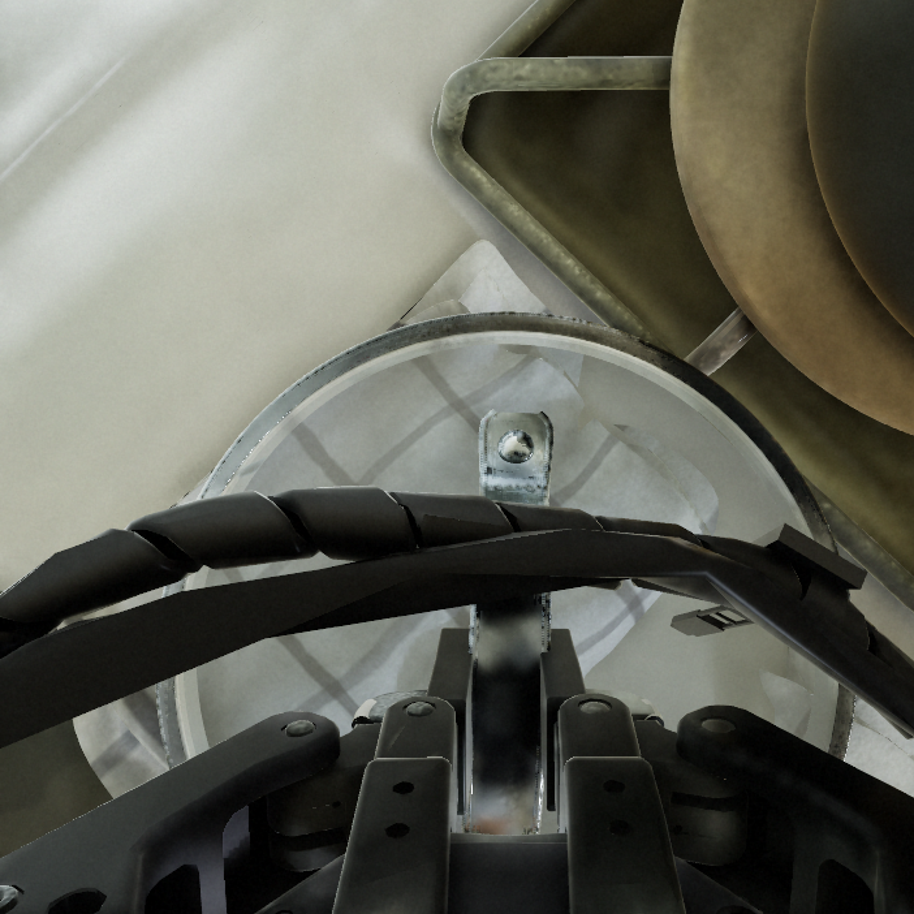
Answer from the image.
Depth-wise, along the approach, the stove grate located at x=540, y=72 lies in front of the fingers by 6.4 cm.
